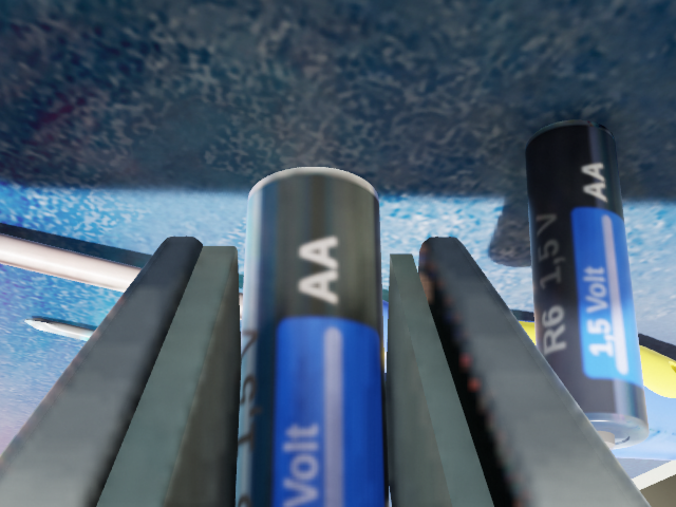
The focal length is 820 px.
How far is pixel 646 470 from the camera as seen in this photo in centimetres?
31.8

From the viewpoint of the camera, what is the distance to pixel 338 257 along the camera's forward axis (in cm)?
7.8

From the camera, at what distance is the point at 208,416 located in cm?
5.4

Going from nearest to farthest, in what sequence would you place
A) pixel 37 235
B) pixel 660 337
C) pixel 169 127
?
pixel 169 127
pixel 37 235
pixel 660 337

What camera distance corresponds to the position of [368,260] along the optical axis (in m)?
0.08

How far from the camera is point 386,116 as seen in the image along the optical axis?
5.18 inches

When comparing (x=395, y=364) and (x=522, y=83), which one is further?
(x=522, y=83)

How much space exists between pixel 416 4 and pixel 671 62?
38mm

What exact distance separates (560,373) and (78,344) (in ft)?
0.50

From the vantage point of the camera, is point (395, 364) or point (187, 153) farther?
point (187, 153)

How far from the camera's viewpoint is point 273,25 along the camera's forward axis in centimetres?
11.5

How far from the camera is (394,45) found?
0.12 m

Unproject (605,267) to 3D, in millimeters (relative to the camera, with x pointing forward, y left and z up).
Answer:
(117, -38, -2)

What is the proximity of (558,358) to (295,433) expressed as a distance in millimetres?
55

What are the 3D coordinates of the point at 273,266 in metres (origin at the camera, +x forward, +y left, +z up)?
(0.078, 0.006, -0.001)

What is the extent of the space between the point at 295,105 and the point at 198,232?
47mm

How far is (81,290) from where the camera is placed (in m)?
0.19

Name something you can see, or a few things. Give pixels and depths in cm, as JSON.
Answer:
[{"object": "battery", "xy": [583, 298], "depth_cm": 11.5}]
